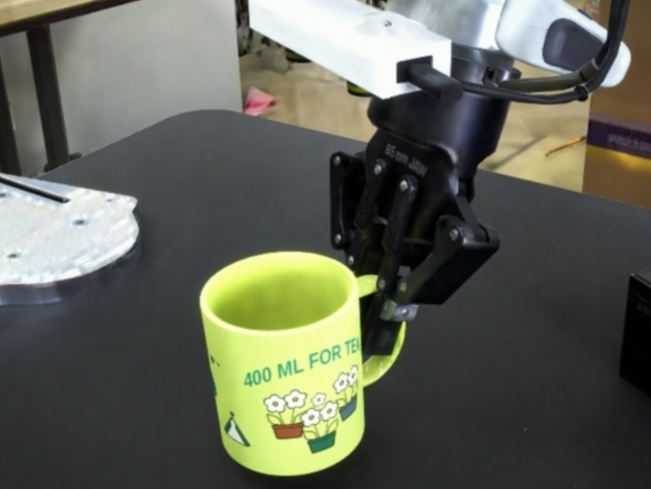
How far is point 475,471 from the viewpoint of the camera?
2.044 ft

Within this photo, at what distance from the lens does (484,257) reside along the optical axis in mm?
560

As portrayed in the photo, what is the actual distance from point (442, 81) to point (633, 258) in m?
0.438

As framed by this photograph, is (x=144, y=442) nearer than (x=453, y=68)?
No

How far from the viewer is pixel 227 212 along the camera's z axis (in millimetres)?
939

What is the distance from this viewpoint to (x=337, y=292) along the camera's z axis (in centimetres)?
60.4

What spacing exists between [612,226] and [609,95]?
1.188m

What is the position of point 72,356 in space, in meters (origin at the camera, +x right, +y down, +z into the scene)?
(-0.176, 0.078, 0.744)

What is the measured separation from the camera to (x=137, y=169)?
102.9 centimetres

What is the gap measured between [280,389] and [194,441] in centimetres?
12.1

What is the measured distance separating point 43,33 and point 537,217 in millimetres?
1284

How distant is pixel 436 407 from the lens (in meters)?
0.679

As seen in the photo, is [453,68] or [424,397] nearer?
[453,68]

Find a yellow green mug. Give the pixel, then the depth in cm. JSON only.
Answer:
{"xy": [307, 377], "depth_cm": 55.8}

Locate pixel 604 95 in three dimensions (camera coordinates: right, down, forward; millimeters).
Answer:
(525, -279, 2019)

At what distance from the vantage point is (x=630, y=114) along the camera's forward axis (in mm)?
1998

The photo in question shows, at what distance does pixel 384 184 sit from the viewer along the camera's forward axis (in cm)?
59.8

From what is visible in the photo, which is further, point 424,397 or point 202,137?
point 202,137
